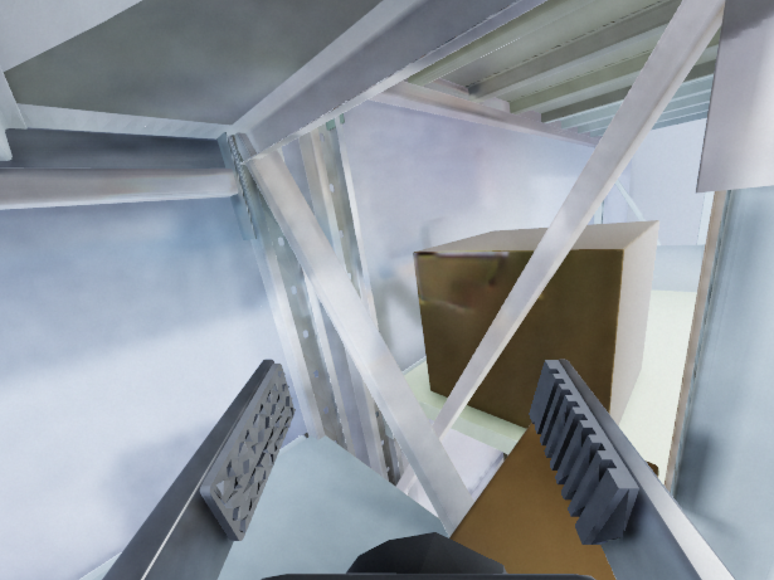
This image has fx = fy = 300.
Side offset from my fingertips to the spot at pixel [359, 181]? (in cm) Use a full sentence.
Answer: The side-to-side move that centers the gripper on the spot at pixel [359, 181] is 7.9 centimeters left.
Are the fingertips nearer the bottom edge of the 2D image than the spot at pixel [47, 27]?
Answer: Yes.
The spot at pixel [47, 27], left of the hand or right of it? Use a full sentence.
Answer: The spot at pixel [47, 27] is positioned to the gripper's left.
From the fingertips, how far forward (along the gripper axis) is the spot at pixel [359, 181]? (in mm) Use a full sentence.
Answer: Along the gripper's pointing direction, the spot at pixel [359, 181] lies ahead of the fingertips by 420 millimeters.
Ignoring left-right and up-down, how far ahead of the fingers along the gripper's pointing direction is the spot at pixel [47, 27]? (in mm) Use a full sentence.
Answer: Along the gripper's pointing direction, the spot at pixel [47, 27] lies ahead of the fingertips by 96 millimeters.
